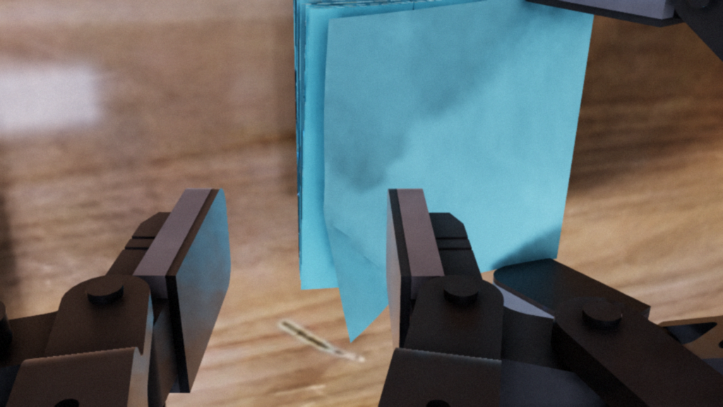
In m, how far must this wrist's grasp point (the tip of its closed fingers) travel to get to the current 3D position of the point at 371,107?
0.037

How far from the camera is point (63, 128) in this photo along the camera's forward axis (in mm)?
197

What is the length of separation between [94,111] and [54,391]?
0.137 meters

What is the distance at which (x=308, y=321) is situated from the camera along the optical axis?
251 mm

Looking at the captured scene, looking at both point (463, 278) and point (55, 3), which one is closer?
point (463, 278)

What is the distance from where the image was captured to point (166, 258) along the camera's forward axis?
11.4cm

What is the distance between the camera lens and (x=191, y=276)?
0.118 m

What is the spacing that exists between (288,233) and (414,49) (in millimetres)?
94

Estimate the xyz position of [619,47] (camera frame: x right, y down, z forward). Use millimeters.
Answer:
(88, -53, 247)

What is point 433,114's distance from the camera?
0.171m

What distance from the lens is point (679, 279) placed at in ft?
1.003

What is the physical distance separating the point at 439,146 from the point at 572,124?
42 millimetres

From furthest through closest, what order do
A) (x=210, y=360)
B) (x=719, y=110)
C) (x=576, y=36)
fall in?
(x=719, y=110) > (x=210, y=360) > (x=576, y=36)

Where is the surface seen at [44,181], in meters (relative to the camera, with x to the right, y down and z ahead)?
(-0.088, -0.006, 0.201)

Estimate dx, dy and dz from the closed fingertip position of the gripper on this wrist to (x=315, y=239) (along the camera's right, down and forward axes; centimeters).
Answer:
(-0.1, 0.1, 4.4)

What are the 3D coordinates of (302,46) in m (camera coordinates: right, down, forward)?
(-0.013, -0.035, 0.163)

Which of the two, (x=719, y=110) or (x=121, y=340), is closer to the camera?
(x=121, y=340)

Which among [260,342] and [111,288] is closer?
[111,288]

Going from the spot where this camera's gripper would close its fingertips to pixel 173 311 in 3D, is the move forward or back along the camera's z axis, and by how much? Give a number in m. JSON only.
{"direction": "back", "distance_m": 0.030}

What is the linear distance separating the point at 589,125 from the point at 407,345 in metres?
0.187

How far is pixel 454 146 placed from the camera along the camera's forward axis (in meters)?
0.180

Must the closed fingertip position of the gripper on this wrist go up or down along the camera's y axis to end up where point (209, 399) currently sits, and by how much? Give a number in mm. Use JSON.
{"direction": "down", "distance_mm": 60}

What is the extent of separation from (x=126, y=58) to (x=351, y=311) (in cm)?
9.2

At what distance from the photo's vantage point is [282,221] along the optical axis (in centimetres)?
23.1

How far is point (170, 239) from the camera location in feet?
0.393

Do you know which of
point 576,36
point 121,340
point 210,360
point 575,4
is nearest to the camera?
point 121,340

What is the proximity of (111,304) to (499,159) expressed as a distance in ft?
0.385
